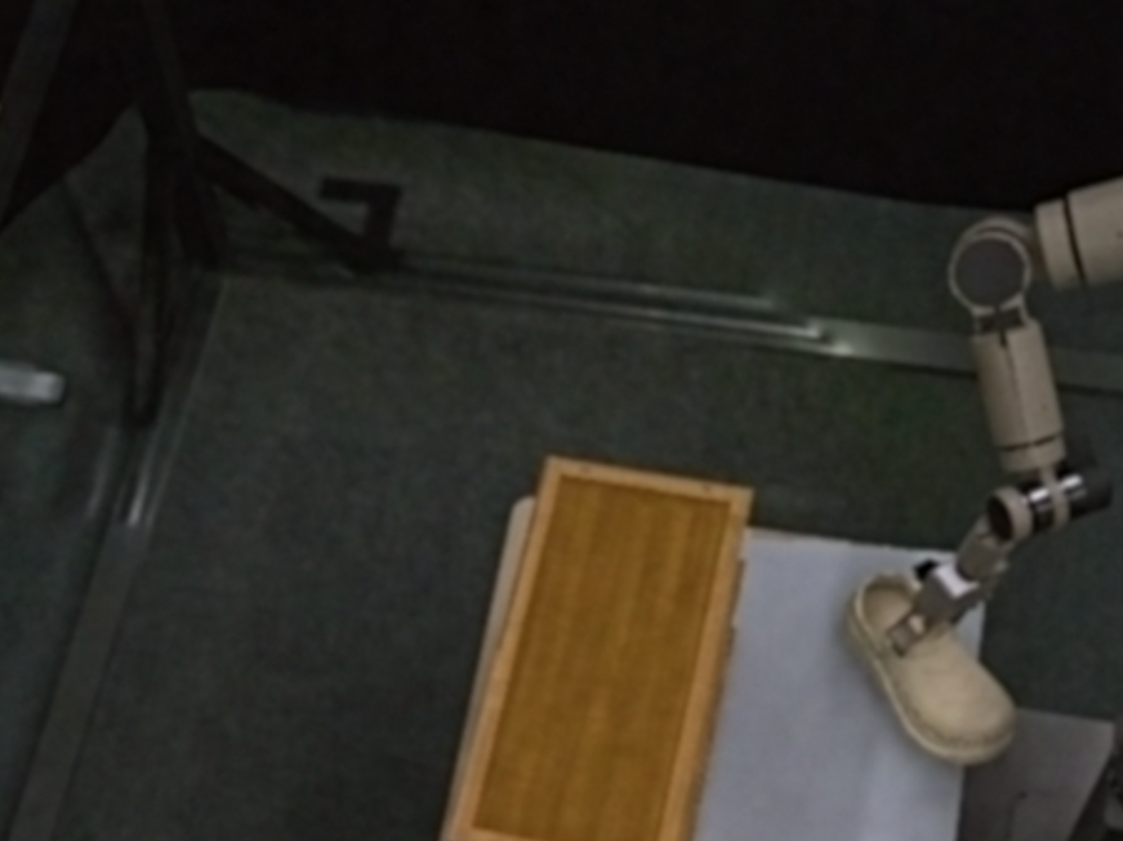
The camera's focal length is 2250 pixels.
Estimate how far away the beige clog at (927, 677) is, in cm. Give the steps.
Real size ≈ 25.4 cm
Edges: (858, 588), (990, 758)
Size in pixels = √((990 − 858)² + (758 − 588)²) = 215 px
Depth = focal length × real size ÷ size in pixels = 2250 × 25.4 ÷ 215 = 265.8 cm
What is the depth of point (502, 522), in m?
3.597
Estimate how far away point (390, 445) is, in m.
3.683
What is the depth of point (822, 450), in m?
3.583
